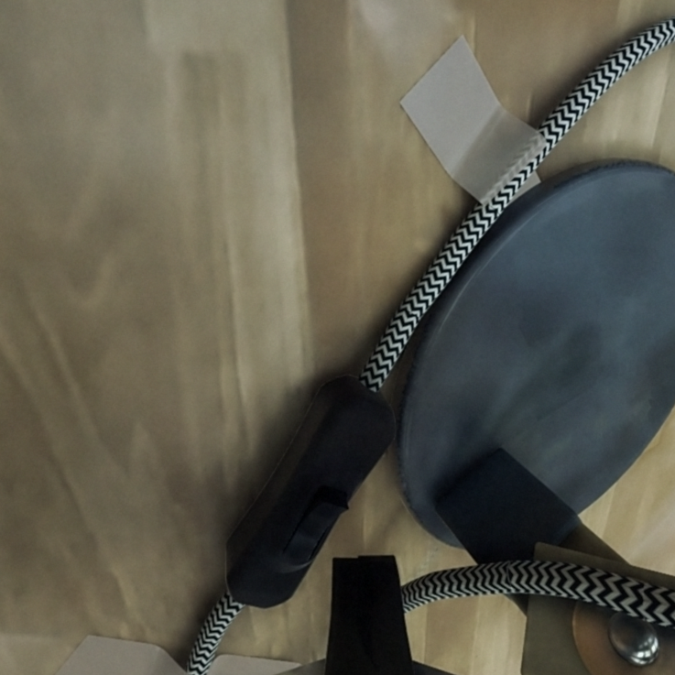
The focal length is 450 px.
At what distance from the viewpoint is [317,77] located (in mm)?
86

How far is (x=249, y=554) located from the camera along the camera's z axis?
4.51 inches

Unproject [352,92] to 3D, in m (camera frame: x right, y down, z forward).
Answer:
(0.003, -0.052, 0.090)

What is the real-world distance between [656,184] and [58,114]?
0.155 m

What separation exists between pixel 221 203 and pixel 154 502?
0.074 metres

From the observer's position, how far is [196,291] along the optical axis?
3.76 inches

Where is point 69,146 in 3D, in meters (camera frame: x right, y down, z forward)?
(-0.046, -0.033, 0.075)

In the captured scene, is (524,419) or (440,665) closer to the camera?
(524,419)

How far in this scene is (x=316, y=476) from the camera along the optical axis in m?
0.109

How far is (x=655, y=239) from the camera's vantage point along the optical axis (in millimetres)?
138

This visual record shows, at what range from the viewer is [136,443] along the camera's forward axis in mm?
105

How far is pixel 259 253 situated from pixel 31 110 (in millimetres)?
46

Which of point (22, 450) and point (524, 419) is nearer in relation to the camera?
point (22, 450)

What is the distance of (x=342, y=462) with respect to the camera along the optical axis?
11.0cm

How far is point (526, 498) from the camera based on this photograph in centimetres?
13.3

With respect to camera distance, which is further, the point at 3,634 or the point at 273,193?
the point at 3,634
